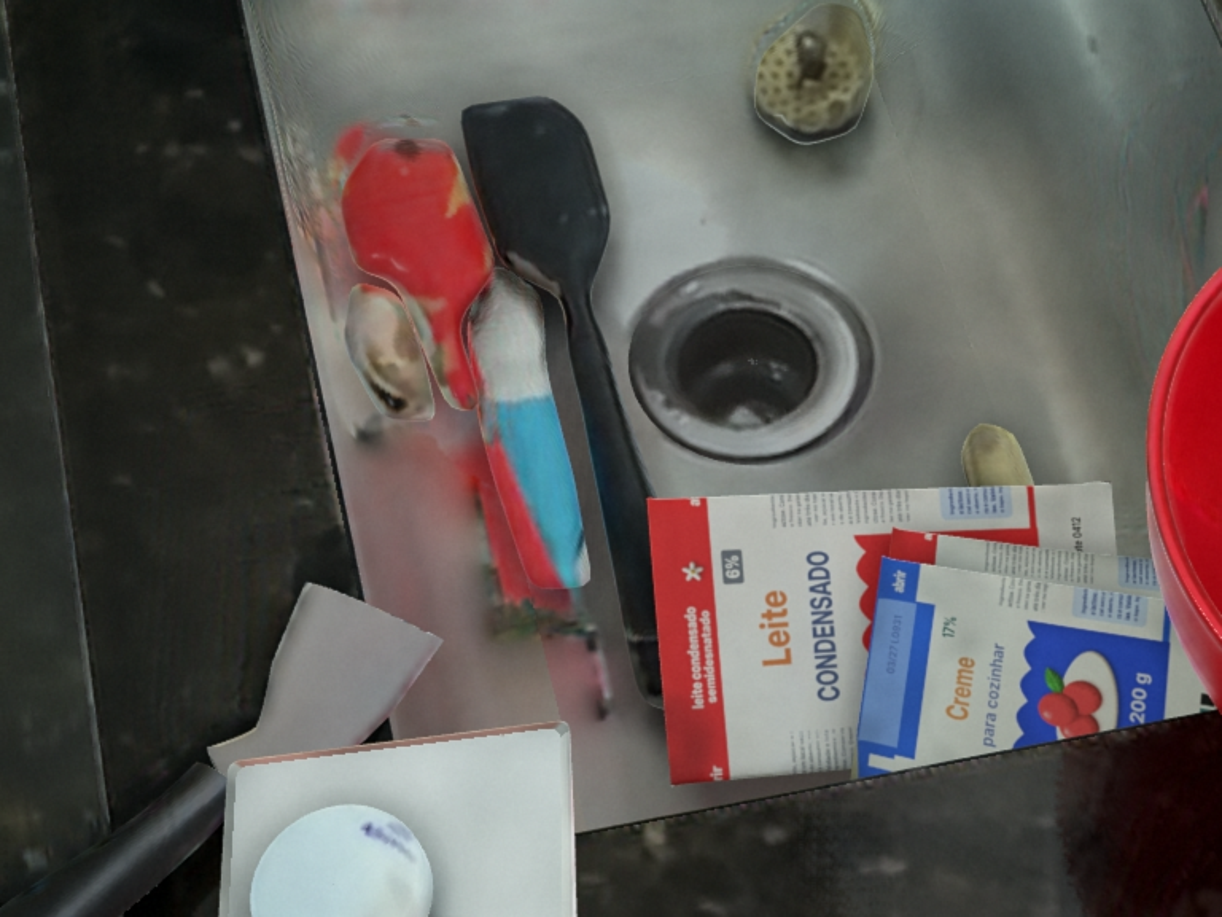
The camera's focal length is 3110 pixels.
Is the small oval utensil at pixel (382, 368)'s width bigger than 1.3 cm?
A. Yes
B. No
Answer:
A
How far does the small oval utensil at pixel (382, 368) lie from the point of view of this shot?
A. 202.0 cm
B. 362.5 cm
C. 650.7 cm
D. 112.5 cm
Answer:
D
